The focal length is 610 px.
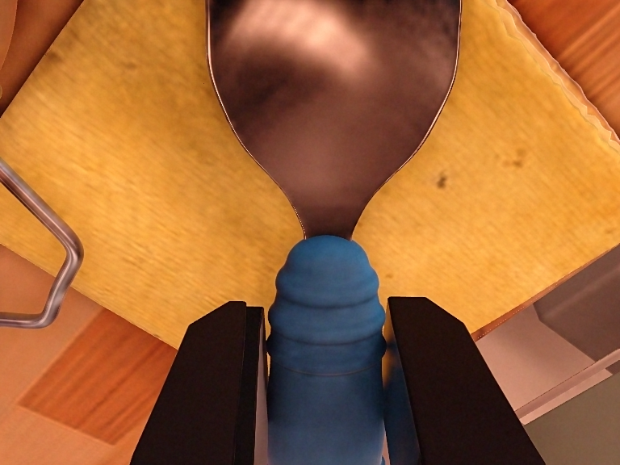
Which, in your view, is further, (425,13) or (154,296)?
(154,296)

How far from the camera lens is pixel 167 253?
0.415ft

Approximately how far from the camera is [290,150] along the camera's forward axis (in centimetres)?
8.6

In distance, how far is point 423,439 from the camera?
75mm

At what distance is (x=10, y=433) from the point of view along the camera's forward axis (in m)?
0.179

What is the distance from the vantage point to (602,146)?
112mm

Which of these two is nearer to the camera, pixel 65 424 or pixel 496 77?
pixel 496 77

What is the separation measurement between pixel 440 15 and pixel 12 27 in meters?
0.070

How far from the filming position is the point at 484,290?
0.439ft

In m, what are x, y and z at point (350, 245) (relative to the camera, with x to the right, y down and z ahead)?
(0.006, 0.002, 0.090)

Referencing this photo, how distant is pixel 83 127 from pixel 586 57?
9.0 cm

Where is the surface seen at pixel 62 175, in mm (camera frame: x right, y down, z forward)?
(-47, -11, 115)

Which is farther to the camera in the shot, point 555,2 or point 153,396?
point 153,396

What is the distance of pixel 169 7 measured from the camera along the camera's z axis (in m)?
0.096

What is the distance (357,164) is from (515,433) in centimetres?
4.1

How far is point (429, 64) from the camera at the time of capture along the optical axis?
0.252 feet

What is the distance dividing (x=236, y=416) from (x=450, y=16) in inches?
2.22
